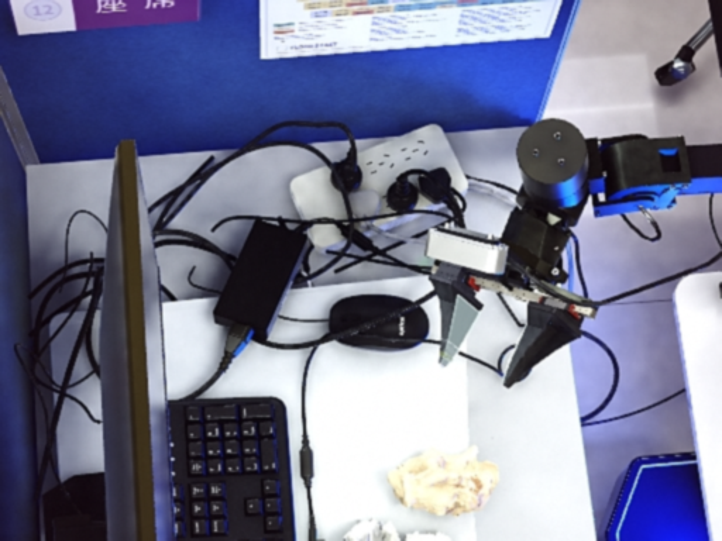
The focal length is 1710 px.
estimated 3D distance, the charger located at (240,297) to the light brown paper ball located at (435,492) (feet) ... 1.0
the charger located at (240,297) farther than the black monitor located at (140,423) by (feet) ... 1.7
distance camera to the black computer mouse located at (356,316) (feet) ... 6.0
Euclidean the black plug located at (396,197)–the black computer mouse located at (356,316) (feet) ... 0.5
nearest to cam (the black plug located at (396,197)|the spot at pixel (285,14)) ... spot at pixel (285,14)
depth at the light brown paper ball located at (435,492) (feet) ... 5.8
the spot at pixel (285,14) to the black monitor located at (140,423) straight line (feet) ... 1.7
